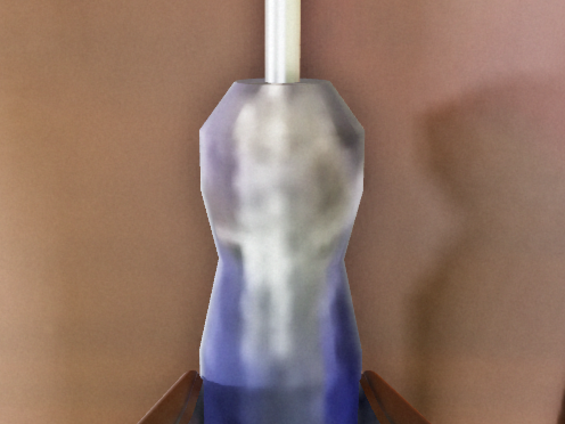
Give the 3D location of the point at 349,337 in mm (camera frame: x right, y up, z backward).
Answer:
(9, -16, -102)

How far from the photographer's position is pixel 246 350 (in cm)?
9.8

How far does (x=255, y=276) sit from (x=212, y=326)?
0.033 feet

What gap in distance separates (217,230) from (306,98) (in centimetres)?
2.0

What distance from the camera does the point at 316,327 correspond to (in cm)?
9.8

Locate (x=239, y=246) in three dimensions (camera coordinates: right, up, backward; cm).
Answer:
(-0.5, -0.4, -9.7)

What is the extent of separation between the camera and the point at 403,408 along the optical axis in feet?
0.299

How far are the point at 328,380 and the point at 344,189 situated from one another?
0.079 ft

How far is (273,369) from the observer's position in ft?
0.318

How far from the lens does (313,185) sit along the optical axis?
0.303 feet

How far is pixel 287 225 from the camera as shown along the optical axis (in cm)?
9.4

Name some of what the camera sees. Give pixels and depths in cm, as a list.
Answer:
- blue handled thin screwdriver [278,293]: 9.7 cm

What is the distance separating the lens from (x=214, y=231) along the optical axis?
0.101 meters

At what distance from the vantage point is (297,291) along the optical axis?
0.097 meters
